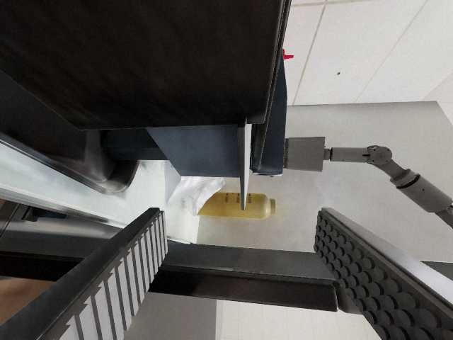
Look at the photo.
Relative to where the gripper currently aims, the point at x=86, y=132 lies 14.5 cm to the left and 4.9 cm up.
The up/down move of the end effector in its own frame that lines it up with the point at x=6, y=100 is 6.8 cm up.
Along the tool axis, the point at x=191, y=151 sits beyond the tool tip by 6.0 cm.
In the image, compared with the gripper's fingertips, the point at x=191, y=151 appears higher.
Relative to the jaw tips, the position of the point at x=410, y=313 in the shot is lower.
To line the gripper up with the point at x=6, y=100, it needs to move 15.2 cm to the left.
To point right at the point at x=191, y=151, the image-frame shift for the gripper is up.
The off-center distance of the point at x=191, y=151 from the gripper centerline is 3.6 cm to the left.
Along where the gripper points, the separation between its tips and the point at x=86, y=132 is 8.9 cm.
